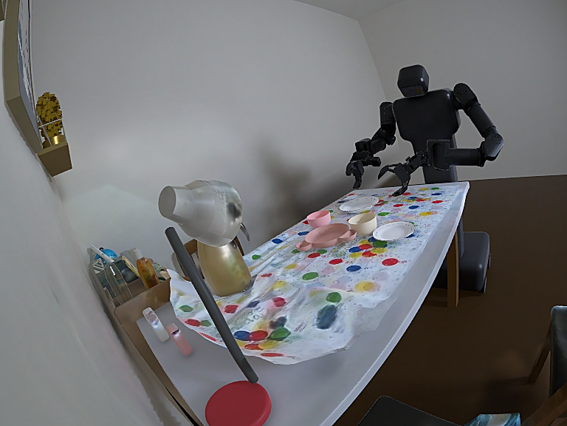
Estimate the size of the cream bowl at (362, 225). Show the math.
True span ≈ 9.9 cm
Edge pixels: (349, 224), (376, 224)
Apparent span = 376 - 349 = 27 px
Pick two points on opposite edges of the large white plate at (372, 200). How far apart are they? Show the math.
True span ≈ 19.2 cm
Edge pixels: (339, 209), (378, 200)
Apparent span = √((378 - 339)² + (209 - 200)²) = 40 px
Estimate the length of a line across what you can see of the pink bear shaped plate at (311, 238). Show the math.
True span ≈ 22.0 cm
Edge pixels: (296, 244), (353, 229)
Apparent span = √((353 - 296)² + (244 - 229)²) = 59 px
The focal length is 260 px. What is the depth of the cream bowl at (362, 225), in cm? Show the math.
Distance from the camera = focal length × true span / apparent span = 260 × 9.9 / 27 = 95.3 cm
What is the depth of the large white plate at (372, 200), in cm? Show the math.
Distance from the camera = focal length × true span / apparent span = 260 × 19.2 / 40 = 124.8 cm
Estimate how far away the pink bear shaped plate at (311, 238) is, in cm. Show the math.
Distance from the camera = focal length × true span / apparent span = 260 × 22.0 / 59 = 96.9 cm
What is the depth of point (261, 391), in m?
0.39
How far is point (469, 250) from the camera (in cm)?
133.1
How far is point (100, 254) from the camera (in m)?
1.09
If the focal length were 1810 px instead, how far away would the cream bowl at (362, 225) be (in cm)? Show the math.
Distance from the camera = focal length × true span / apparent span = 1810 × 9.9 / 27 = 663.7 cm
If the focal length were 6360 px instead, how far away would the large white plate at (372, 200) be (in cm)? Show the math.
Distance from the camera = focal length × true span / apparent span = 6360 × 19.2 / 40 = 3052.8 cm
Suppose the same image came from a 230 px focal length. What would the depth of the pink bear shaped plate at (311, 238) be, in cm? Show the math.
Distance from the camera = focal length × true span / apparent span = 230 × 22.0 / 59 = 85.8 cm
